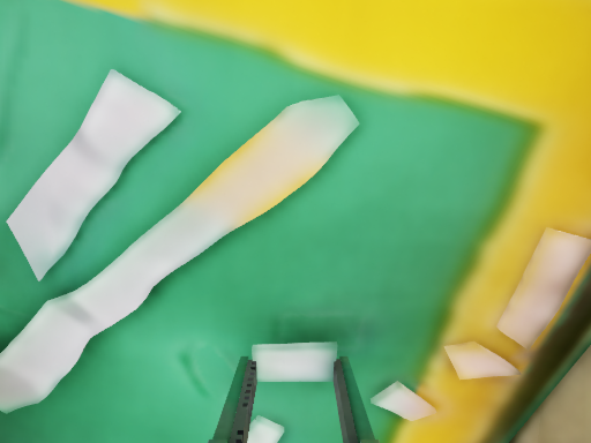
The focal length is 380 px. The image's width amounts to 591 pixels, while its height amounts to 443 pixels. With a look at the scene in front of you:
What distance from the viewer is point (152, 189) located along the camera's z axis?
0.162 meters

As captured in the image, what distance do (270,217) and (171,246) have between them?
4.5cm

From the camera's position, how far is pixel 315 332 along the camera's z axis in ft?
0.633

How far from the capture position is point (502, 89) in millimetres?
146

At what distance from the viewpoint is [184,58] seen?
0.141m

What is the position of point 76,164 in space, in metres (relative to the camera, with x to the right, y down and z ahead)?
(-0.089, -0.023, 0.154)

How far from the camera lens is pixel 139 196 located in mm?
163

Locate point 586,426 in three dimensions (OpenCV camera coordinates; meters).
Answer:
(0.139, 0.098, 0.182)

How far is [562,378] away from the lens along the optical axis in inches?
8.03

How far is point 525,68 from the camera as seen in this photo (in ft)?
0.469

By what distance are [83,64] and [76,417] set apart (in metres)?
0.191

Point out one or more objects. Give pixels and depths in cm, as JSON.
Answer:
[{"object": "dropped packet", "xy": [287, 363], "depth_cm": 17.1}, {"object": "long white strip", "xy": [191, 227], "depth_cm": 16.3}, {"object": "short dropped strip", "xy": [136, 118], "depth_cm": 14.7}]

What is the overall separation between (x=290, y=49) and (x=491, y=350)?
177 mm

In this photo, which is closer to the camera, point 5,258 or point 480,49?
point 480,49

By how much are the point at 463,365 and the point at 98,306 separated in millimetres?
183

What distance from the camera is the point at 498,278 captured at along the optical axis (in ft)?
0.591

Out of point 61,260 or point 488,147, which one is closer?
point 488,147

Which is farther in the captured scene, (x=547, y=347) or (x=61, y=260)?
(x=547, y=347)
